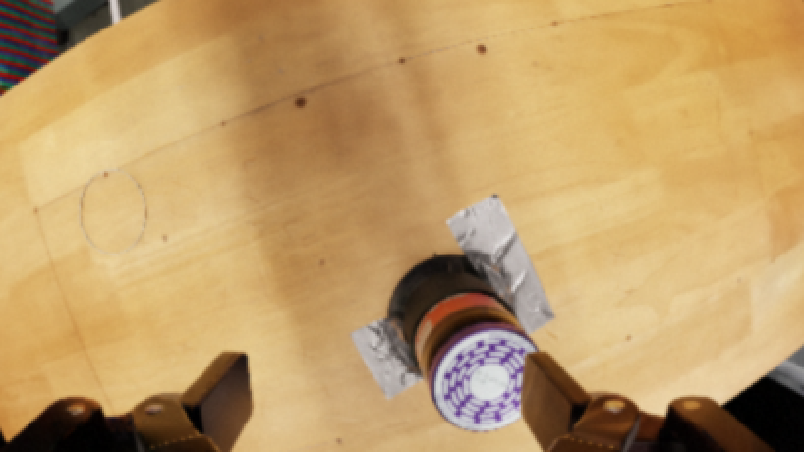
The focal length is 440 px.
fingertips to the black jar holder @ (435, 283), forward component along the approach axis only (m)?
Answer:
0.19 meters
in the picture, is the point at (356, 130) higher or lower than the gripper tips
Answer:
Higher
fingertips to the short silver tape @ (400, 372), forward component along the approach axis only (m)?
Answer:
0.22 meters
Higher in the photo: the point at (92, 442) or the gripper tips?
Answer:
The gripper tips
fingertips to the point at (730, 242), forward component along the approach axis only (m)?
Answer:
0.22 meters
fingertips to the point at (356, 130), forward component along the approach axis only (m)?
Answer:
0.22 meters
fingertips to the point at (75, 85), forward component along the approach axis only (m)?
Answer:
0.22 meters
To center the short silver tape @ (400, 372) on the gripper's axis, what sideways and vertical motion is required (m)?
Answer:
Right 0.02 meters; down 0.10 meters
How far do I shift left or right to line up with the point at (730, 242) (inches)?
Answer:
Right 15 inches
